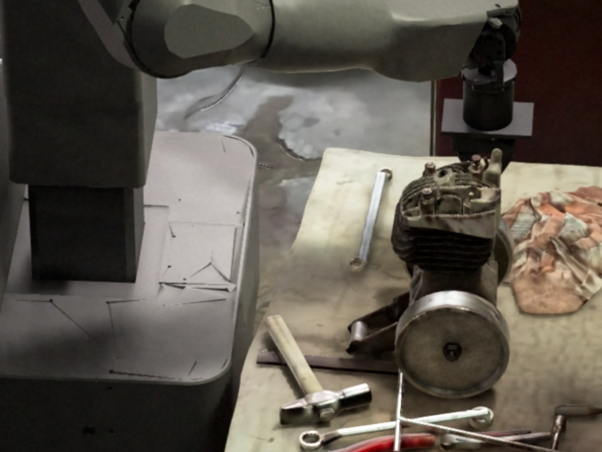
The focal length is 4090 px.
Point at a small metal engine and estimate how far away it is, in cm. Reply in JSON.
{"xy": [421, 328], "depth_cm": 448.3}
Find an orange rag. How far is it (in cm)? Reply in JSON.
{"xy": [568, 255], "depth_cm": 471.7}
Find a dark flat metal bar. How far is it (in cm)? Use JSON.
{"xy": [315, 364], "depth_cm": 456.8}
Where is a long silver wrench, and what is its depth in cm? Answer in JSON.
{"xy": [369, 230], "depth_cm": 475.8}
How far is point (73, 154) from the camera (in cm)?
465.1
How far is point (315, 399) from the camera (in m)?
4.487
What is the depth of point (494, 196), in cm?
445.3
